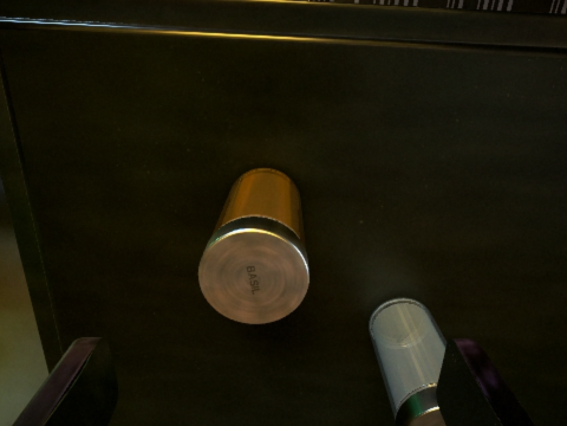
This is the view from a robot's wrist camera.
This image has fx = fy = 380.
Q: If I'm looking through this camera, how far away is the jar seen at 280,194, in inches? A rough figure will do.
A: Somewhere near 7 in.
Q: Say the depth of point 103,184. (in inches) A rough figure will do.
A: About 9 in from the camera.
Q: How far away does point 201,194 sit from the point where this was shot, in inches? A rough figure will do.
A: It's 9 in away.
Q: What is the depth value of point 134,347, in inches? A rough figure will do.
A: Roughly 11 in from the viewpoint.
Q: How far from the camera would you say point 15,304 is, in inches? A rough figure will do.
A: Point 15,304 sits about 29 in away.
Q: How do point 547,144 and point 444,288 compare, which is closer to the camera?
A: Point 547,144 is closest.
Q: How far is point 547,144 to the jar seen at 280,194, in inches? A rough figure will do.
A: Roughly 6 in in a straight line.
